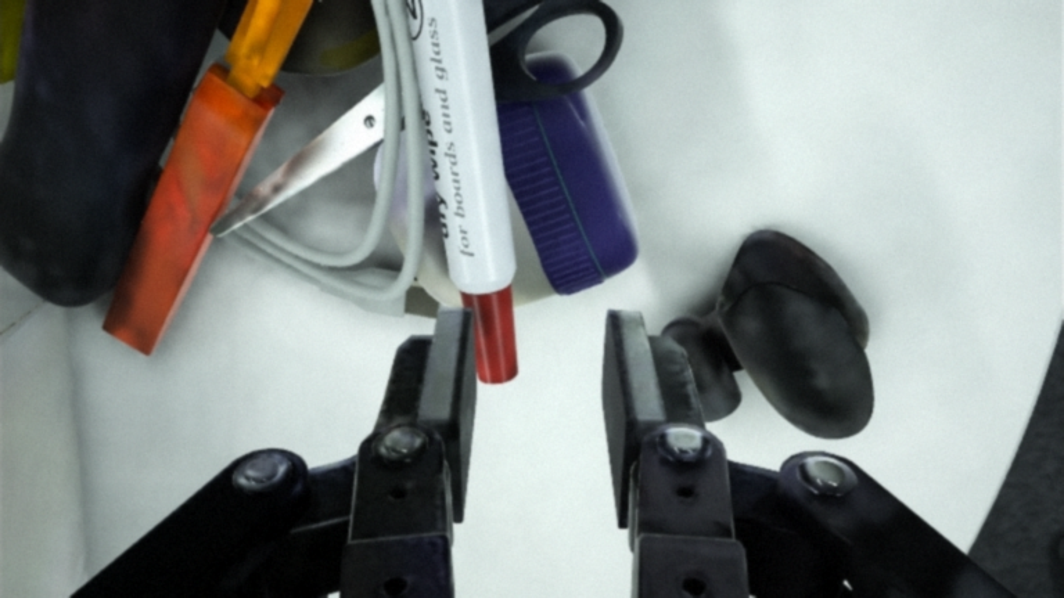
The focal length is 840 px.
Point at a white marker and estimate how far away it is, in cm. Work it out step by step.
Location: (473, 128)
Opposite edges: (429, 149), (499, 140)
Size in pixels = sqrt((499 - 429)^2 + (149 - 140)^2) = 71 px
True size: about 1.8 cm
Depth = focal length * true size / size in pixels = 840 * 1.8 / 71 = 21.3 cm
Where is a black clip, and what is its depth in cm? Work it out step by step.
Location: (822, 378)
Opposite edges: (718, 297), (861, 430)
Size in pixels = sqrt((861 - 718)^2 + (430 - 297)^2) = 195 px
True size: about 6.1 cm
Depth = focal length * true size / size in pixels = 840 * 6.1 / 195 = 26.3 cm
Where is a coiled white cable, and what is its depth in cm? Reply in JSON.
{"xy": [394, 292], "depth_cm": 26.3}
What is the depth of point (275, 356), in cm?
33.0
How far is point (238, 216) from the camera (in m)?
0.27
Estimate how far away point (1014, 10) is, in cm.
24.4
